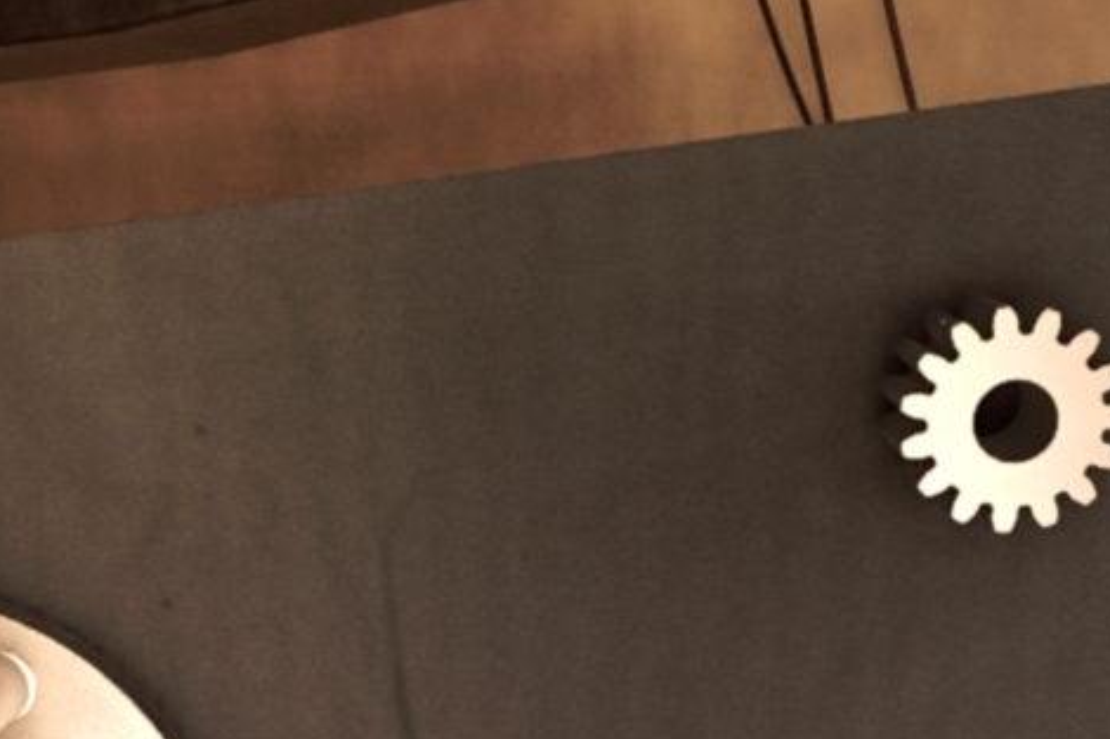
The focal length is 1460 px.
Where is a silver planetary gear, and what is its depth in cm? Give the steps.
Pixel: (1045, 369)
Edges: (951, 516), (1054, 309)
Apparent size = √((1054 − 951)² + (516 − 309)²) = 231 px
True size ≈ 4.2 cm
Depth = focal length × true size / apparent size = 1460 × 4.2 / 231 = 26.5 cm
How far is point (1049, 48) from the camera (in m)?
1.125
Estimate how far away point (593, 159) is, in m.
0.285
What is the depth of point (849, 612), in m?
0.302
